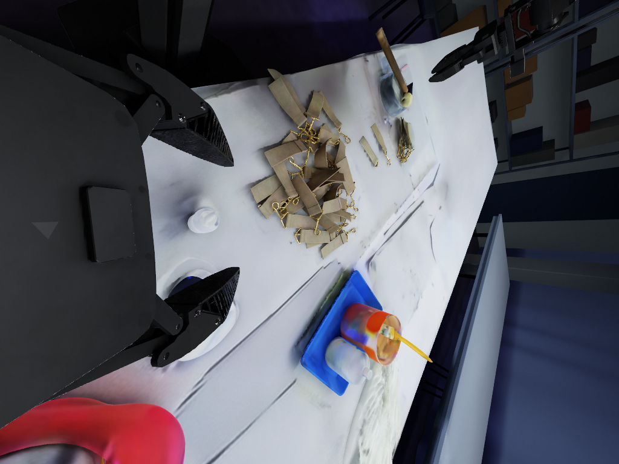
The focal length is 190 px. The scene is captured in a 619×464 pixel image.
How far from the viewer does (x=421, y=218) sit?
936mm

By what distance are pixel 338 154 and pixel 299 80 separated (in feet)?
0.68

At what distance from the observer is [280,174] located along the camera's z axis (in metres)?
0.44

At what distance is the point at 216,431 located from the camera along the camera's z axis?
1.214 feet

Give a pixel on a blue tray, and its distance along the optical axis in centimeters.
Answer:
(332, 329), 56.0 centimeters

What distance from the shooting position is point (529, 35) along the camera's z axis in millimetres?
510

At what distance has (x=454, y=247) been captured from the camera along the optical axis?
3.956 ft

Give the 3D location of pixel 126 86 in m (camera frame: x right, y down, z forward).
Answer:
(-0.076, -0.060, 0.079)

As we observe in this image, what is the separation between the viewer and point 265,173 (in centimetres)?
43.1

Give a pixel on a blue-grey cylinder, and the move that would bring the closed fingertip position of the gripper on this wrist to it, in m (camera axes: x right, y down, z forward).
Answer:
[392,86], offset (0.362, -0.502, 0.479)

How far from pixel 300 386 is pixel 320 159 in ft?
1.94

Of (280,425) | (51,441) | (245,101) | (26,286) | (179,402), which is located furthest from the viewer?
(280,425)

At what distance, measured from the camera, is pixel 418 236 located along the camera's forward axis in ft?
3.02

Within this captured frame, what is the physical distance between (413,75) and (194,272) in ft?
3.87

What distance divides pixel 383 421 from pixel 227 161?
0.91m

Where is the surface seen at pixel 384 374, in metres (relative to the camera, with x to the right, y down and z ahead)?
(0.259, 0.492, 0.658)

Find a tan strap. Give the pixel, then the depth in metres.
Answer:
(341, 239), 0.572 metres

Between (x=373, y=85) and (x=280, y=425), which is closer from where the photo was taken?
(x=280, y=425)

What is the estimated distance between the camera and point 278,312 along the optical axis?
453mm

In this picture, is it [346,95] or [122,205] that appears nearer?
[122,205]

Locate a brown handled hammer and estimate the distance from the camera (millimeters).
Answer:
[389, 57], 639 millimeters
